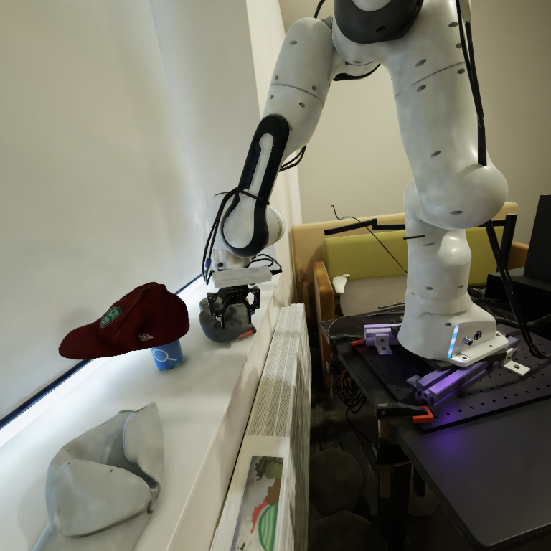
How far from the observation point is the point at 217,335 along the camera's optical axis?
2.283ft

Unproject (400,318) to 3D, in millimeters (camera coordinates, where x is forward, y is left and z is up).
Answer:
(778, -408, -142)

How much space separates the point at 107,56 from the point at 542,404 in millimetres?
1476

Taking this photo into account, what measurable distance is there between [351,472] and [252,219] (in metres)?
1.018

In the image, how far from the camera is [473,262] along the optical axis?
1.630 metres

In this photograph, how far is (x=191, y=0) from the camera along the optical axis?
39.67 inches

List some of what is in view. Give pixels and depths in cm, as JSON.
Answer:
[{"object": "picture card", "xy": [254, 524], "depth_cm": 44.4}, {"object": "grey cap", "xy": [125, 481], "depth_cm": 33.6}, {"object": "dark red cap", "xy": [144, 312], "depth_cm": 55.6}]

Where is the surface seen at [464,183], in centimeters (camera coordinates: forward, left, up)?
(35.1, -27.8, 13.6)

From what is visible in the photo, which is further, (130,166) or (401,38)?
(130,166)

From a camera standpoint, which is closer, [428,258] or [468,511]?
[468,511]

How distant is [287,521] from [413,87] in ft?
2.751

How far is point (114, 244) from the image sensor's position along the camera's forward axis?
0.767m

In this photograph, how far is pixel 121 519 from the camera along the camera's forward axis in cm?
30.6

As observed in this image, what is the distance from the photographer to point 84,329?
0.548 metres

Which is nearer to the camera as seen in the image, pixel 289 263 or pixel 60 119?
pixel 60 119

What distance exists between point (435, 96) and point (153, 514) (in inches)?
29.65

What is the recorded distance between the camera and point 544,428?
41.6 centimetres

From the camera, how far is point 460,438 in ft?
1.375
